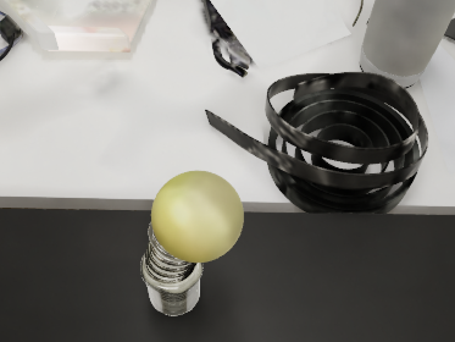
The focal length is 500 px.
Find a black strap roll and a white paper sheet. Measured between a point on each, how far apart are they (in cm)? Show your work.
Black strap roll: pixel (359, 123), depth ≈ 67.8 cm
White paper sheet: pixel (270, 4), depth ≈ 74.6 cm
Difference in the image plane ≈ 23.0 cm
Depth difference = 74.6 - 67.8 = 6.8 cm
Straight-line distance = √(difference in the image plane² + depth difference²) = √(23.0² + 6.8²) = 24.0 cm
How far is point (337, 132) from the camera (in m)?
0.669
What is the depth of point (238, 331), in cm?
50.8
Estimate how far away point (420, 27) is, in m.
0.647
